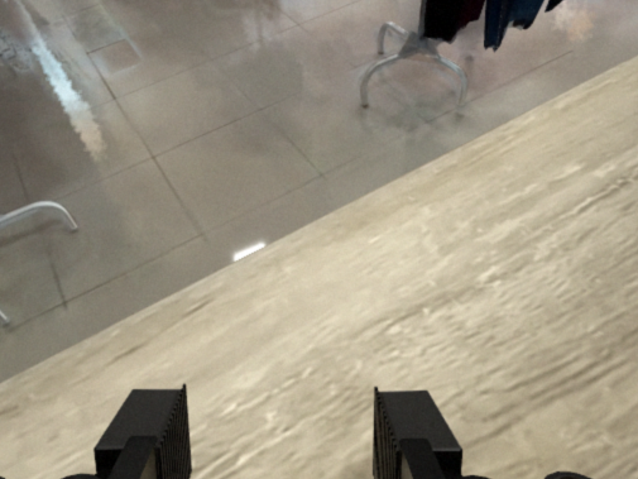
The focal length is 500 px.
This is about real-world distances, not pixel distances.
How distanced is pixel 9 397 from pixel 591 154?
16.50 inches

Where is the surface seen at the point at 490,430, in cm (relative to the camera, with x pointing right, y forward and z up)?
(8.6, 25.9, -9.6)

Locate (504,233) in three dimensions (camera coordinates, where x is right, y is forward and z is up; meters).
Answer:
(0.121, 0.338, 0.004)

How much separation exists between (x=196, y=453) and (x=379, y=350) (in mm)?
114

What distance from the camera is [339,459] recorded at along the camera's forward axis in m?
0.253

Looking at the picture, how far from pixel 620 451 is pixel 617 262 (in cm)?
11.8

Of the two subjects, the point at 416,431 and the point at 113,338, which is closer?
the point at 416,431

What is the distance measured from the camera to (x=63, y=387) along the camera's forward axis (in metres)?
0.285

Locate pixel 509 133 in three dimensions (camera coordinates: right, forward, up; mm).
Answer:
(147, 400, 82)

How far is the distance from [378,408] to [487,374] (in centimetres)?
21.6

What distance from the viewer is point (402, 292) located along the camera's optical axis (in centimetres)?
31.4

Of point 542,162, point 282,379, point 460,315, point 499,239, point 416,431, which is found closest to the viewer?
point 416,431

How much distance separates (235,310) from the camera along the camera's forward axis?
312 mm

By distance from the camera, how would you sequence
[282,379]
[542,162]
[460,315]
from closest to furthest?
1. [282,379]
2. [460,315]
3. [542,162]

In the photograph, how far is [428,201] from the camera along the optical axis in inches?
14.18

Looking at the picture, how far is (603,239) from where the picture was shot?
33.1cm

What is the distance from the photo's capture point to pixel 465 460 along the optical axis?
0.250 metres

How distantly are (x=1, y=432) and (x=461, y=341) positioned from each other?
0.861ft

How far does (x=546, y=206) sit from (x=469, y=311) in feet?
0.339

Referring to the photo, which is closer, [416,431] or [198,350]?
[416,431]

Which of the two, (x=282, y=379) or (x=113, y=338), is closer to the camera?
(x=282, y=379)

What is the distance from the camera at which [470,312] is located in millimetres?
302

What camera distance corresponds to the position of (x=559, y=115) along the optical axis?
41.0cm
